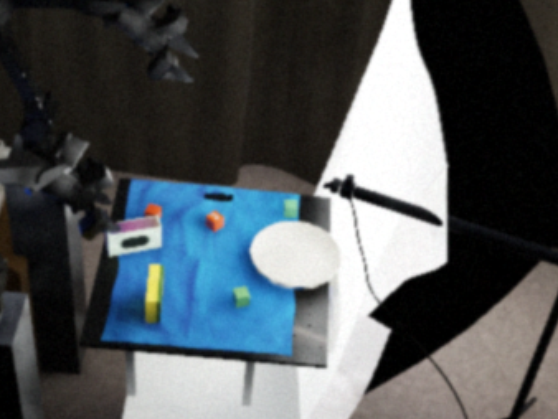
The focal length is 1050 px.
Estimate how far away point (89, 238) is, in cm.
209.9
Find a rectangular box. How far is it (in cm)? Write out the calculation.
Pixel: (134, 235)
Opposite edges: (105, 240), (161, 230)
Span in pixels = sqrt((161 - 105)^2 + (240 - 230)^2) = 57 px
Actual span ≈ 12.1 cm
Distance from the camera = focal length * actual span / span in pixels = 1050 * 12.1 / 57 = 222.9 cm
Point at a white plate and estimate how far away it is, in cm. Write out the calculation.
Pixel: (281, 251)
Opposite edges: (250, 255), (341, 255)
Span in pixels = 341 - 250 = 91 px
Actual span ≈ 20.0 cm
Distance from the camera = focal length * actual span / span in pixels = 1050 * 20.0 / 91 = 230.8 cm
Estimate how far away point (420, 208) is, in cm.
177.7
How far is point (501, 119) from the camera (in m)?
2.209
